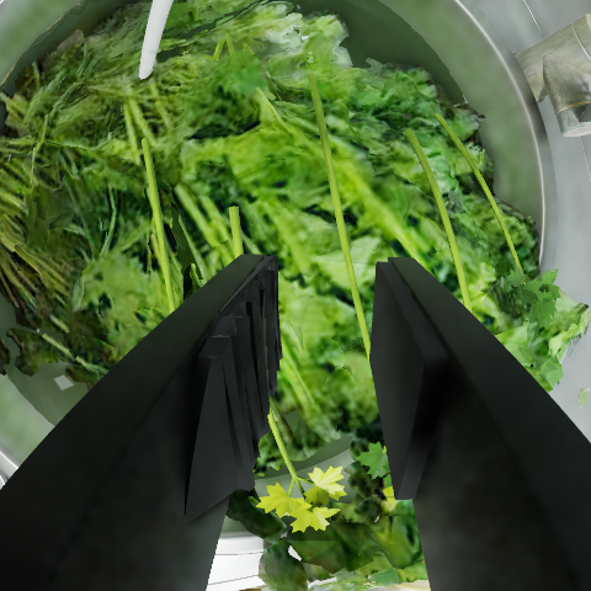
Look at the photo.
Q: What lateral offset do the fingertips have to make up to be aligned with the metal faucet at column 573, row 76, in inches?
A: It comes to 6.6 inches right.
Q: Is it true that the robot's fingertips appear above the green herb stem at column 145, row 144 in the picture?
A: No.
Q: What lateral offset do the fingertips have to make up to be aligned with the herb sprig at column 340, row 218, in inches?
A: It comes to 0.2 inches right.
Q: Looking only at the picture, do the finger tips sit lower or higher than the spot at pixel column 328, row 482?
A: The finger tips are higher in the picture.
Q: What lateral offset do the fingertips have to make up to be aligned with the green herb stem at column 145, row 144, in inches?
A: It comes to 3.9 inches left.
